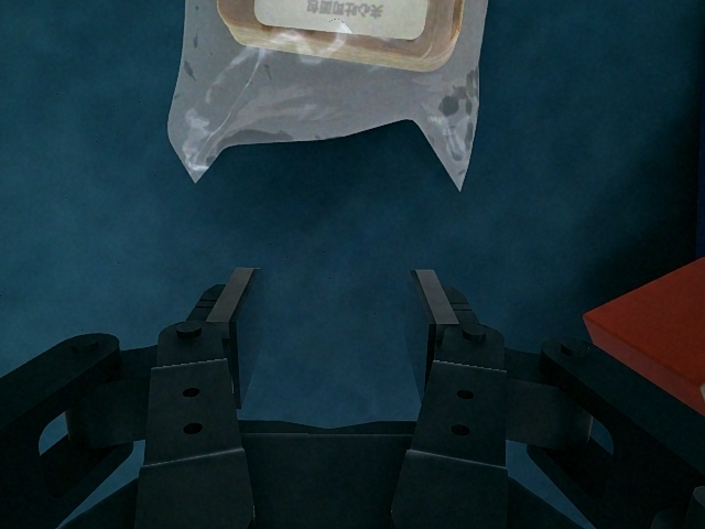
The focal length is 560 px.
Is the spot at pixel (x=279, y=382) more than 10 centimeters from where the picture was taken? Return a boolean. True
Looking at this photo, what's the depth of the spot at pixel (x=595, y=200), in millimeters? The depth is 210 millimeters.
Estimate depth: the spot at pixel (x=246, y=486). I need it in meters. The camera is 0.061 meters from the spot at pixel (x=246, y=486).
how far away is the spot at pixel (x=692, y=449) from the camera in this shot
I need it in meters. It's roughly 0.081 meters from the lens.
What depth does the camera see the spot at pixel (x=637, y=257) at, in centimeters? Approximately 21.4 centimeters.
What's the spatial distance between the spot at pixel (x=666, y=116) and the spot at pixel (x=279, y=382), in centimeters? Around 17.8 centimeters, point to point.
